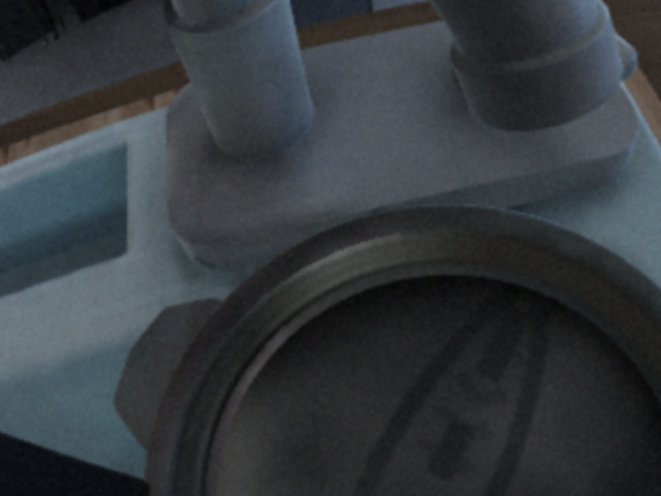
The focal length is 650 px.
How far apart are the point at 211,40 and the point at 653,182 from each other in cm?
10.5

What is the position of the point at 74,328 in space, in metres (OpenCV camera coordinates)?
(-0.061, 0.018, 0.145)

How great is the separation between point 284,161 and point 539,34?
3.55 inches

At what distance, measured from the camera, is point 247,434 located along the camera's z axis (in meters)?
0.073

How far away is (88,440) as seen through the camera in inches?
6.81

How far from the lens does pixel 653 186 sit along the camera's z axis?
0.141 meters

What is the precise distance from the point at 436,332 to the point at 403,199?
65mm

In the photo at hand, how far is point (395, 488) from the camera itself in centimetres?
6.8

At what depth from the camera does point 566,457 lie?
66 millimetres

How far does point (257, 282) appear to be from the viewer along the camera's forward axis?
7.0 cm

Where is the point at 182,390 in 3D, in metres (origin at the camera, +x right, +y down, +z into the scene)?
(-0.016, 0.015, 0.067)

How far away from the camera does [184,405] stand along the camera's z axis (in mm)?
67

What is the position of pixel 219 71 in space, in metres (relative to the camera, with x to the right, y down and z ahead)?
(-0.022, -0.033, 0.122)

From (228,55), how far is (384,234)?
65mm

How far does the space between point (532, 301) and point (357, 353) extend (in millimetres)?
21

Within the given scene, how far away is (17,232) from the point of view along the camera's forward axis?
7.44 inches

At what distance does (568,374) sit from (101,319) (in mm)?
111

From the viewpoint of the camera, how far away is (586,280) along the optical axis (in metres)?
0.066
